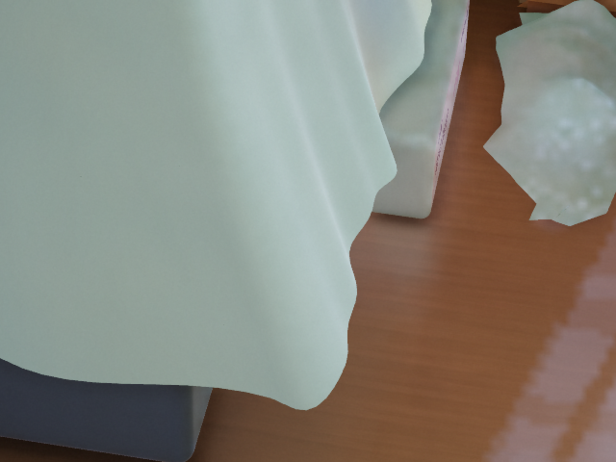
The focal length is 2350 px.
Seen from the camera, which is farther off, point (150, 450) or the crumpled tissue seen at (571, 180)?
The crumpled tissue seen at (571, 180), I'd say.
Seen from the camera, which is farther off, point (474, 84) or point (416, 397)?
Point (474, 84), I'd say.
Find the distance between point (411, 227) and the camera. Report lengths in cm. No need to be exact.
Point (411, 227) sits about 121 centimeters away.
